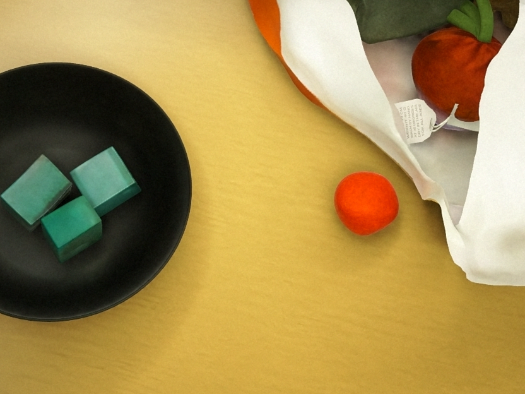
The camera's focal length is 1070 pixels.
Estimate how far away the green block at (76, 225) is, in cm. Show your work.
Physical span ≈ 3.9 cm
Edges: (47, 243), (97, 213)
Span in the image = √((97 - 47)² + (243 - 213)²) = 58 px
Depth = focal length × physical span / span in the image = 1070 × 3.9 / 58 = 71.9 cm
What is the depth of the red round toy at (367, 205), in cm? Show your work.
Physical span ≈ 4.4 cm
Edges: (351, 173), (380, 230)
Span in the image = √((380 - 351)² + (230 - 173)²) = 64 px
Depth = focal length × physical span / span in the image = 1070 × 4.4 / 64 = 73.6 cm
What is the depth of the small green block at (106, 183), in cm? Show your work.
Physical span ≈ 3.8 cm
Edges: (90, 158), (119, 204)
Span in the image = √((119 - 90)² + (204 - 158)²) = 54 px
Depth = focal length × physical span / span in the image = 1070 × 3.8 / 54 = 75.3 cm
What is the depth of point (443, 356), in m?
0.754
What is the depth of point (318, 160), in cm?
78.5
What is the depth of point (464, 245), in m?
0.682
